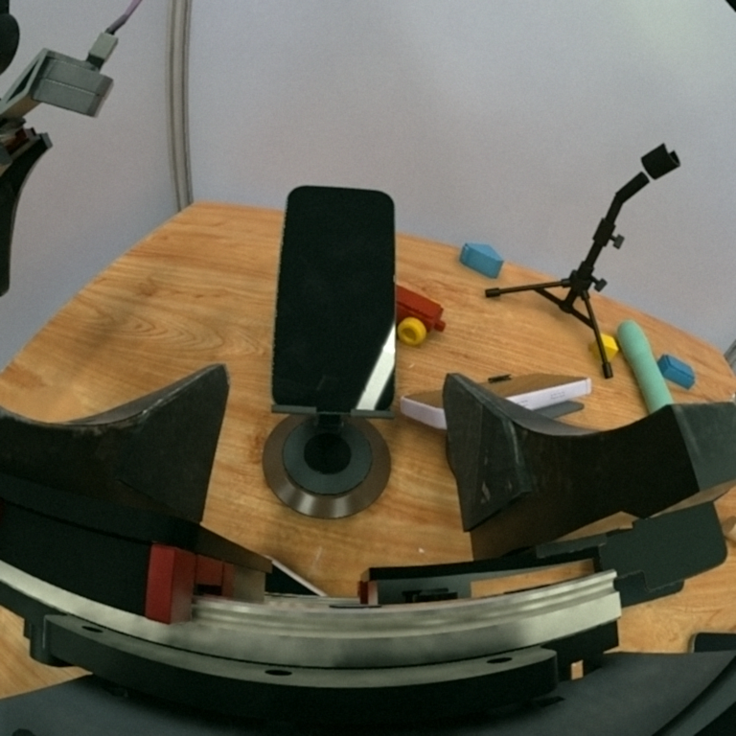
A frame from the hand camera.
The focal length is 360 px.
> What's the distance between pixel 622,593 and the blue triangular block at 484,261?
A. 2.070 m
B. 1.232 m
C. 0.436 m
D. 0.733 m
C
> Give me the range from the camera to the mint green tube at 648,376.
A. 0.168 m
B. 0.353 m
B
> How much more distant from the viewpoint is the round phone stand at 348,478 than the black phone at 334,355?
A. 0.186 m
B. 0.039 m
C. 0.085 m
B
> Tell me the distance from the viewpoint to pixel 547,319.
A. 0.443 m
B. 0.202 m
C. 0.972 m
A
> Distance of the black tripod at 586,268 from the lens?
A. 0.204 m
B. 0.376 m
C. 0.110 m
B
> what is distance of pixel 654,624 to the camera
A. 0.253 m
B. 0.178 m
B
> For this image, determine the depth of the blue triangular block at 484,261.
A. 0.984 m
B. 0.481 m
B
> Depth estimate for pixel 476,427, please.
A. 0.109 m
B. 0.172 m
A
